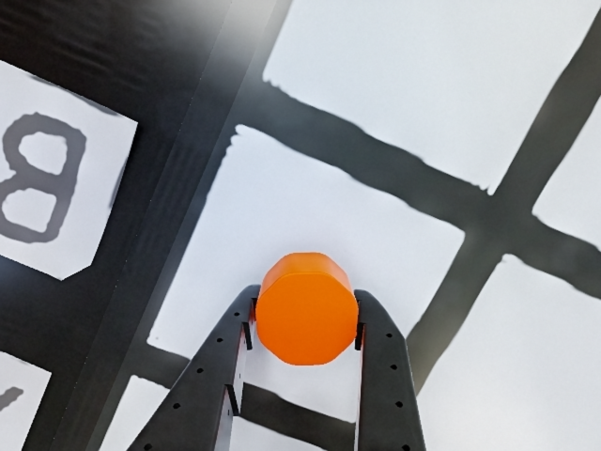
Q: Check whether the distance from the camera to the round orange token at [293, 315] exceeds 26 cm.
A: no
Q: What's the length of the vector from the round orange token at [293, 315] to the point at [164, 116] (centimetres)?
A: 7.4 cm
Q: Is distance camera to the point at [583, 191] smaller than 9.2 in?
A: yes
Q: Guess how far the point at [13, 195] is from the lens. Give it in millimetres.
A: 126 mm
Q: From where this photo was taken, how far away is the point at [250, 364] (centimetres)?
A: 14.0 cm
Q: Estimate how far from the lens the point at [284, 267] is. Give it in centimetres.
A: 11.7 cm
